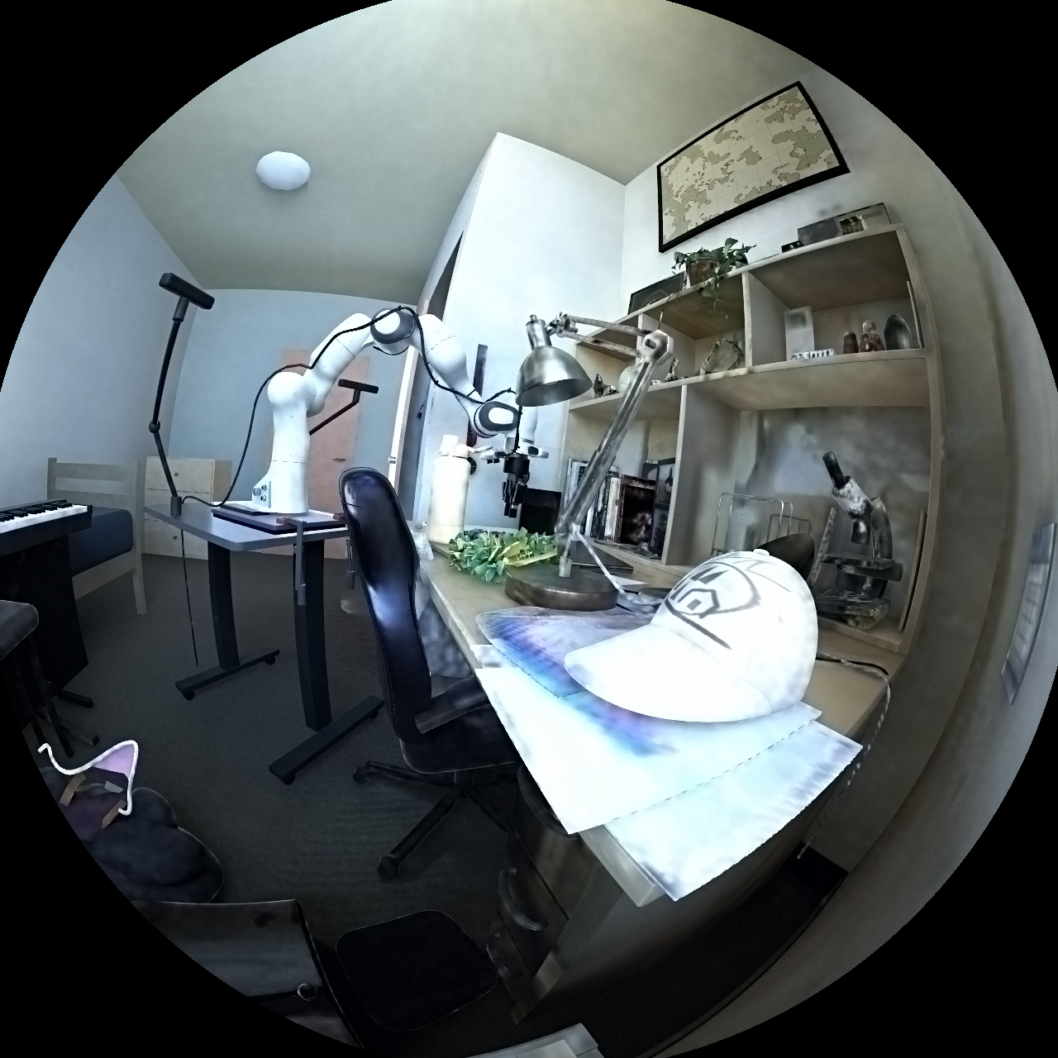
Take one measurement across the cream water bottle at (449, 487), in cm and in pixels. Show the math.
Physical size ≈ 20.7 cm
Endpoints: (443, 543), (453, 455)
Size in the image = √((453 − 443)² + (543 − 455)²) = 89 px
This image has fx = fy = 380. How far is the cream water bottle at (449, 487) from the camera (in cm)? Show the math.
Depth = focal length × physical size / size in the image = 380 × 20.7 / 89 = 88.4 cm
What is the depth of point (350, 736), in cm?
106.6
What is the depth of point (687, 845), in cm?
12.1
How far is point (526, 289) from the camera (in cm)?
133.9
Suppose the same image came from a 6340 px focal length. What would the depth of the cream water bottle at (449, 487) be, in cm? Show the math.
Depth = focal length × physical size / size in the image = 6340 × 20.7 / 89 = 1474.6 cm
